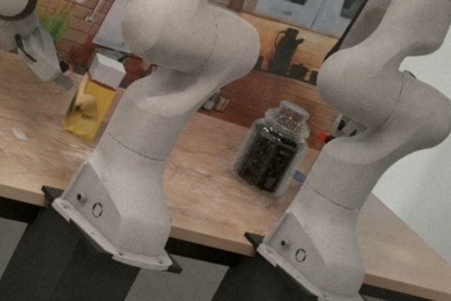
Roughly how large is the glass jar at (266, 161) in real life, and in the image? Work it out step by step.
True size ≈ 13.8 cm
Endpoints: (252, 189), (285, 127)
Size in the image = √((285 − 252)² + (189 − 127)²) = 70 px
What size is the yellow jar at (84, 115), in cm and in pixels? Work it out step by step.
True size ≈ 11.0 cm
Endpoints: (75, 134), (101, 82)
Size in the image = √((101 − 75)² + (134 − 82)²) = 58 px
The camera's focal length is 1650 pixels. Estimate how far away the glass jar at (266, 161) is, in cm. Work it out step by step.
Depth = focal length × true size ÷ size in the image = 1650 × 13.8 ÷ 70 = 325.3 cm
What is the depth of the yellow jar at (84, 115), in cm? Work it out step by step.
Depth = focal length × true size ÷ size in the image = 1650 × 11.0 ÷ 58 = 312.9 cm
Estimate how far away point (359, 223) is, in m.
3.36
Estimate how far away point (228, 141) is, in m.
3.46
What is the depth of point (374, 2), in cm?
316.4
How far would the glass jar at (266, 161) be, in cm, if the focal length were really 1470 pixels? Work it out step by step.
Depth = focal length × true size ÷ size in the image = 1470 × 13.8 ÷ 70 = 289.8 cm
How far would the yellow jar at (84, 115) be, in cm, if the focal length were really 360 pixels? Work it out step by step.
Depth = focal length × true size ÷ size in the image = 360 × 11.0 ÷ 58 = 68.3 cm
